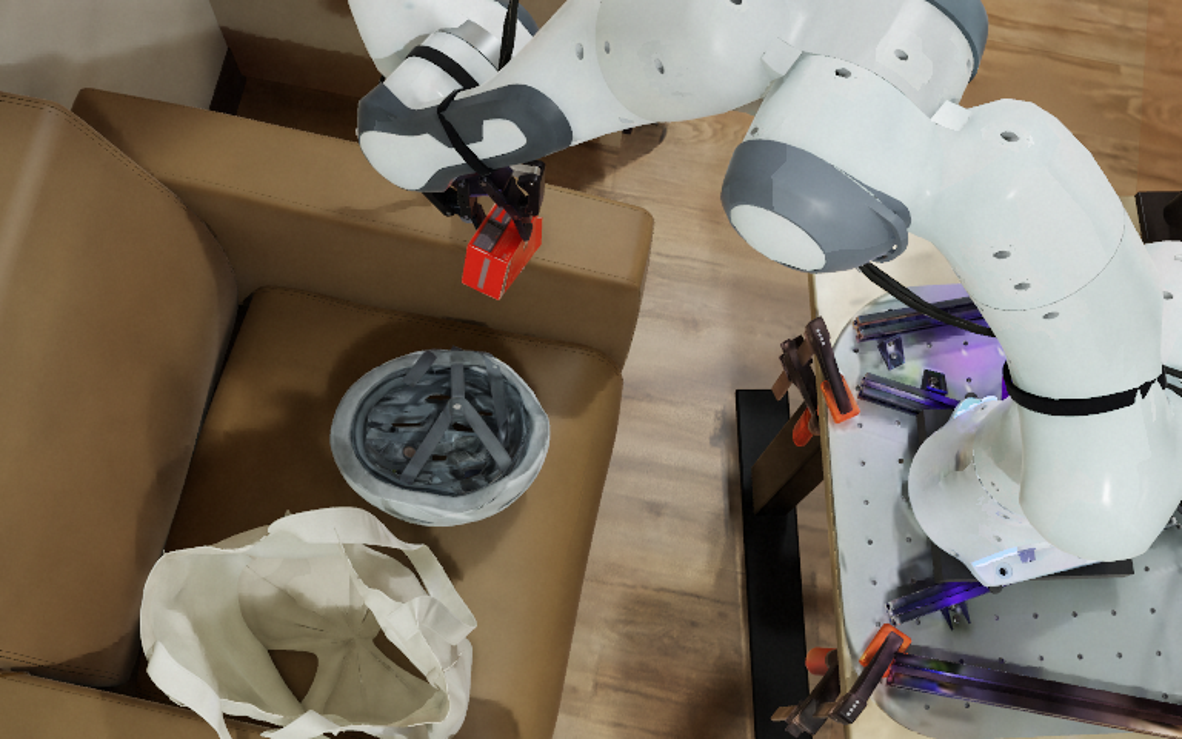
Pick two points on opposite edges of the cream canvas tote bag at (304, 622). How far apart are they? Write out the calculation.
Actual size ~ 36.1 cm
Opposite edges: (140, 622), (476, 622)
Size in pixels = 476 - 140 = 336 px
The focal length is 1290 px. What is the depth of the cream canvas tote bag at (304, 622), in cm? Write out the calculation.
Depth = focal length * actual size / size in pixels = 1290 * 36.1 / 336 = 138.6 cm
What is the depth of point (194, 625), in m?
1.348
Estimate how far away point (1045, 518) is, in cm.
91.7
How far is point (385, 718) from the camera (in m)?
1.507
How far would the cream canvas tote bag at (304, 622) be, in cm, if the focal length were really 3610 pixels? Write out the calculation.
Depth = focal length * actual size / size in pixels = 3610 * 36.1 / 336 = 387.9 cm
